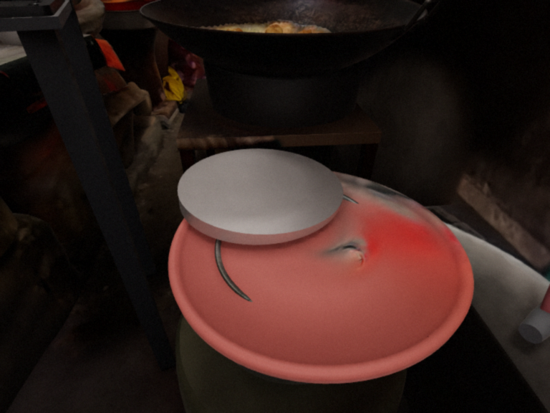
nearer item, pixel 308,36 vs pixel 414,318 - pixel 414,318
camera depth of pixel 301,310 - 12.2 inches
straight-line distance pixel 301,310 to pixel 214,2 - 39.3 inches
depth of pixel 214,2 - 38.2 inches
